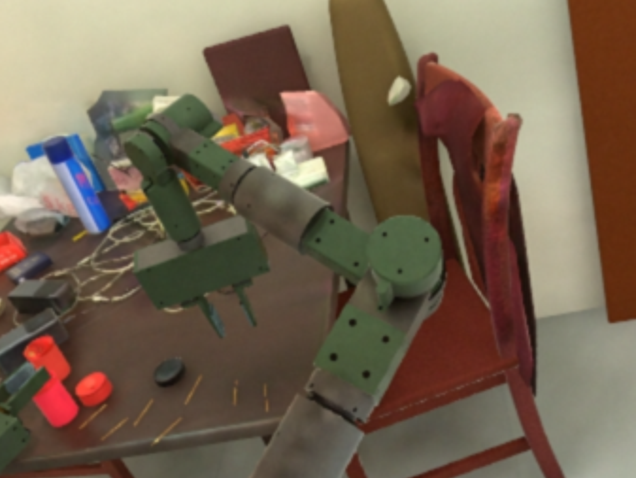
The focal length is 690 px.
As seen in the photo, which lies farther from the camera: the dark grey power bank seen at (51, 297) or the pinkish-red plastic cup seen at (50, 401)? The dark grey power bank
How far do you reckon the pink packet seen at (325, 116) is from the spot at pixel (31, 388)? 0.86 m
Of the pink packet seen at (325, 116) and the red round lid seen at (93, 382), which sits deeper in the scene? The pink packet
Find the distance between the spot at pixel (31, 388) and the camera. 1.02 m
